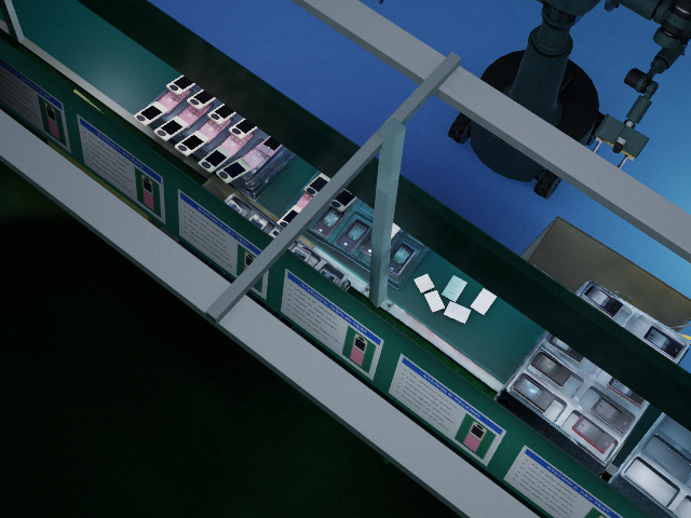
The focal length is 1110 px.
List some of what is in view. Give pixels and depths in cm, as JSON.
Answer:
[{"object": "grey metal post", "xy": [379, 262], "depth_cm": 304.5}, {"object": "flip phone", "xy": [218, 159], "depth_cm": 338.3}]

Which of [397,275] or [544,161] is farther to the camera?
[397,275]

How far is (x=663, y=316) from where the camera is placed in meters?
3.687

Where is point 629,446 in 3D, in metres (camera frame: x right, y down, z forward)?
(0.799, 0.526, 3.121)

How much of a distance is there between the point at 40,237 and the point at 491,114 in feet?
4.868

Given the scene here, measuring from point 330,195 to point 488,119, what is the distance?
44.2cm

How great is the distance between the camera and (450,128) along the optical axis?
441.2 centimetres

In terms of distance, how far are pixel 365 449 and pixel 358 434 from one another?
2.724 feet

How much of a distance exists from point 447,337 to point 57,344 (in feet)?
3.703

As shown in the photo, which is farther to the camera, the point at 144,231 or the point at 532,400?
the point at 532,400

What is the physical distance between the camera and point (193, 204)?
8.970ft

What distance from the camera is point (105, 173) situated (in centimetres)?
295.3

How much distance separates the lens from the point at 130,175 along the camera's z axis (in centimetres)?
286.1

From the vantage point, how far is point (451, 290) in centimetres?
331.7

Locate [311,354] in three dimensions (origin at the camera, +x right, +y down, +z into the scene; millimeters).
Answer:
(-72, 201, 2341)

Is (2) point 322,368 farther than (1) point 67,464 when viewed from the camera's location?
No

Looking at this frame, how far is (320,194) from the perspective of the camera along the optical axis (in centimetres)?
248.3

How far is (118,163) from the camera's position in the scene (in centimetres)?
285.9
